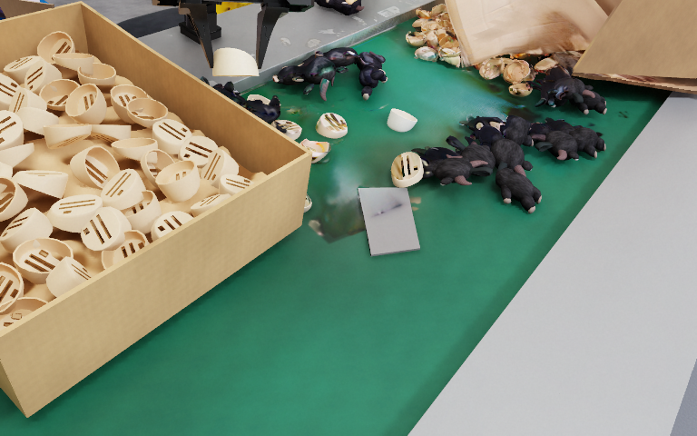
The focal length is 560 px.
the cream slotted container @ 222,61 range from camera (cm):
67
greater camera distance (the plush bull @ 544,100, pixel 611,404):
plush bull @ 544,100
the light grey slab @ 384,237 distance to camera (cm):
87
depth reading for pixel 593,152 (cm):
113
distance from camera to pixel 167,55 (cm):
111
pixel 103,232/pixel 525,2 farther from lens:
pixel 525,2
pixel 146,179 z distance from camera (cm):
75
